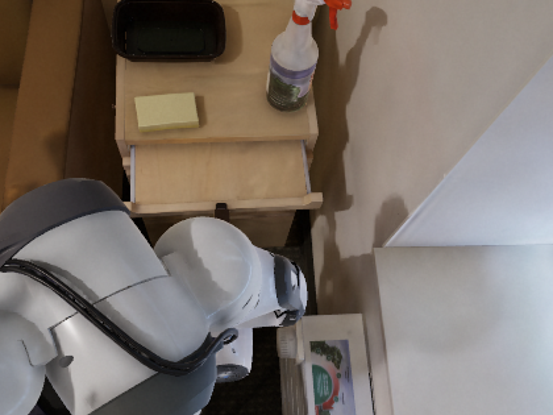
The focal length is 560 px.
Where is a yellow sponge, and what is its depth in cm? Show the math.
Location: (165, 111)
Edges: (136, 114), (195, 109)
Apparent span = sqrt((195 - 136)^2 + (114 - 109)^2) = 59 px
Real span ≈ 11.0 cm
Depth = focal length * real span / apparent span = 560 * 11.0 / 59 = 104.4 cm
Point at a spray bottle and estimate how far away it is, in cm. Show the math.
Location: (296, 59)
Edges: (270, 59), (314, 70)
Apparent span = sqrt((314 - 270)^2 + (70 - 59)^2) = 45 px
Real span ≈ 8.3 cm
Depth = focal length * real span / apparent span = 560 * 8.3 / 45 = 103.3 cm
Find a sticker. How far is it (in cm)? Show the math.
Location: (332, 403)
Edges: (313, 382), (352, 379)
Apparent span = sqrt((352 - 313)^2 + (382 - 379)^2) = 39 px
Real span ≈ 7.6 cm
Depth = focal length * real span / apparent span = 560 * 7.6 / 39 = 109.1 cm
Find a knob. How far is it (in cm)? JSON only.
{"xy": [283, 347], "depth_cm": 108.2}
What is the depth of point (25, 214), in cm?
39.8
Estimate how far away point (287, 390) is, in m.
1.33
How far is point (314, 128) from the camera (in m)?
1.11
